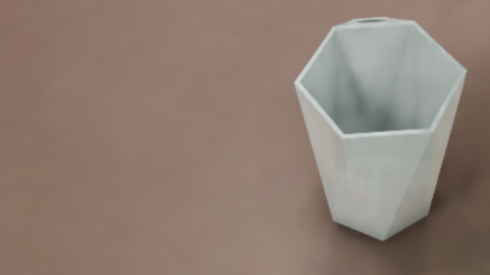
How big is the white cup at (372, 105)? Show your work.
Actual size ≈ 12.2 cm
Endpoints: (340, 224), (397, 18)
Size in pixels = √((397 - 340)² + (224 - 18)²) = 214 px
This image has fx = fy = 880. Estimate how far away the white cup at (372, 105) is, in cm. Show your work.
Depth = focal length × actual size / size in pixels = 880 × 12.2 / 214 = 50.2 cm
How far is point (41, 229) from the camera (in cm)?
53.0
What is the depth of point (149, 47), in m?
0.617
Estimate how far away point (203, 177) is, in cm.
54.5
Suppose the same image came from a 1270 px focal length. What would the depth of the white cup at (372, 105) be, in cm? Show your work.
Depth = focal length × actual size / size in pixels = 1270 × 12.2 / 214 = 72.4 cm
